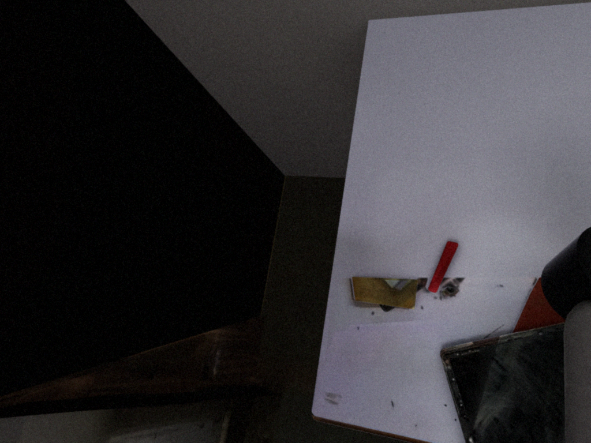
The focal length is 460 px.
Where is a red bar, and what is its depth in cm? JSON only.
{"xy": [445, 260], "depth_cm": 61.2}
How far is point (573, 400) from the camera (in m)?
0.291
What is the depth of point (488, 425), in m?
0.542
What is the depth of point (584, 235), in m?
0.329
